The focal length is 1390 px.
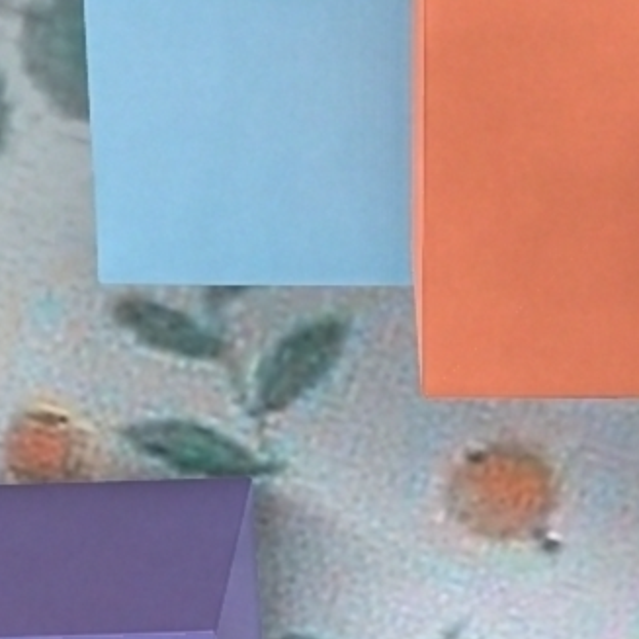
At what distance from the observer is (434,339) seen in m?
0.158

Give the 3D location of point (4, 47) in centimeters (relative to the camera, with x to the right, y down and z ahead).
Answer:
(-6.4, -5.6, 29.0)

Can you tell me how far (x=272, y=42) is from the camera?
0.715 ft

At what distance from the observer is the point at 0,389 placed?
312 millimetres

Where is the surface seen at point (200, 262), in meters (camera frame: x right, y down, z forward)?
(-0.019, -0.009, 0.229)

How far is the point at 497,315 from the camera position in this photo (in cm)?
15.7

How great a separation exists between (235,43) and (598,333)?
0.288ft

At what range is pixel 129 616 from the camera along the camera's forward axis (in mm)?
256

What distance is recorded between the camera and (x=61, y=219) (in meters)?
0.300

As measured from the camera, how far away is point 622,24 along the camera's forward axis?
147mm

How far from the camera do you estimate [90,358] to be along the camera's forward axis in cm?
30.9

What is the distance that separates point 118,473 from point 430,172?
0.181 metres

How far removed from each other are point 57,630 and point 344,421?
84 millimetres

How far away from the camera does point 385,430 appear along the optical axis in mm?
311

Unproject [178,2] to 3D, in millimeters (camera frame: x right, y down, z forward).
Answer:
(-22, -49, 217)

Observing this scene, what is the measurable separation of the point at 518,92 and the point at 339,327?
0.158m
